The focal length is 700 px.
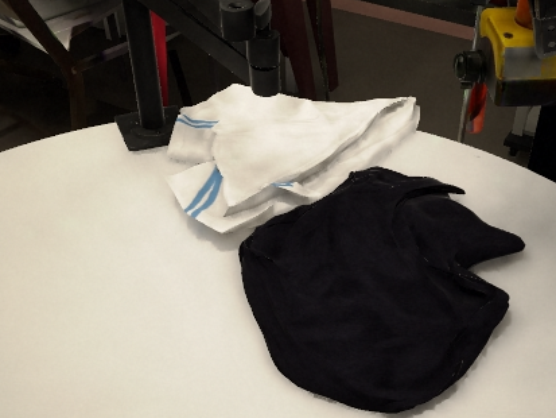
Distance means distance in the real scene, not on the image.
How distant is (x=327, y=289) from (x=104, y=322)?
0.636ft

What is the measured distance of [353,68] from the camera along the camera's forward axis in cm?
254.0

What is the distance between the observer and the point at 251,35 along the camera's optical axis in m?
0.545

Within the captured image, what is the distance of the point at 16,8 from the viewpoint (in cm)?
154.3

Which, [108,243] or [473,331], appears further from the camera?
[108,243]

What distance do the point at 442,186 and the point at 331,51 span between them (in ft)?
5.215

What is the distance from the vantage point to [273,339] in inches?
22.99

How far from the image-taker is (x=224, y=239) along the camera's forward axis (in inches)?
27.64

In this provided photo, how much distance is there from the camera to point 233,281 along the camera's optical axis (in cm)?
65.4

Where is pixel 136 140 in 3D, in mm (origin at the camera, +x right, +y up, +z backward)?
(-164, 79, -838)

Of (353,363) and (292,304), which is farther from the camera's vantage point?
(292,304)

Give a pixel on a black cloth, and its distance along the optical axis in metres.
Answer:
[330,294], 0.606 metres

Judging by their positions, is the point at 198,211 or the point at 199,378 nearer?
the point at 199,378

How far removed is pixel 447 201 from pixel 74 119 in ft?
4.244

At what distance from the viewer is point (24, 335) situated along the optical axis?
1.994 feet

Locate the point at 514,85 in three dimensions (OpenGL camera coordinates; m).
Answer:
(0.197, 0.102, -0.572)

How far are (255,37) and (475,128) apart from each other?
46.1 centimetres

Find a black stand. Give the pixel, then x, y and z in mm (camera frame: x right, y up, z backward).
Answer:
(197, 12), at (-71, 174, -637)

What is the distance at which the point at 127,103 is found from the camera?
2.360 m

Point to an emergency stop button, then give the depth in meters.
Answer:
(508, 27), 0.571 meters
